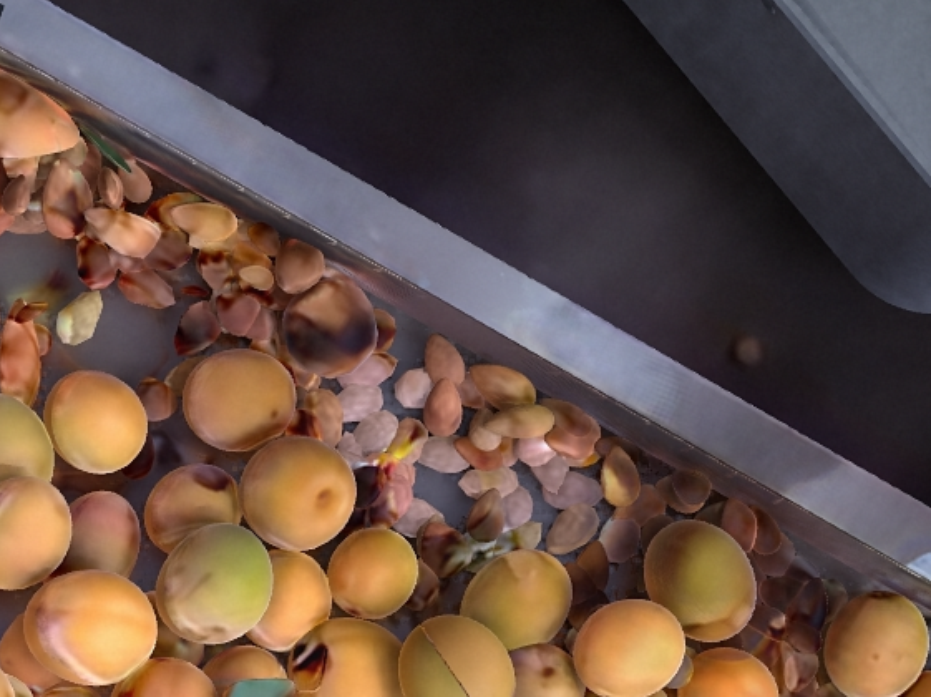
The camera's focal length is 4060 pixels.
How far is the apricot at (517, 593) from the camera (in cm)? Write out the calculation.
Real size ≈ 3.7 cm
Endpoints: (483, 567), (561, 627)
Apparent size = √((561 - 483)² + (627 - 567)²) = 98 px
Distance from the camera = focal length × real size / apparent size = 4060 × 3.7 / 98 = 153.3 cm
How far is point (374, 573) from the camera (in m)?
1.524
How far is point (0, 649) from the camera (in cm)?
152.4
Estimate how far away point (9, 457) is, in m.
1.521
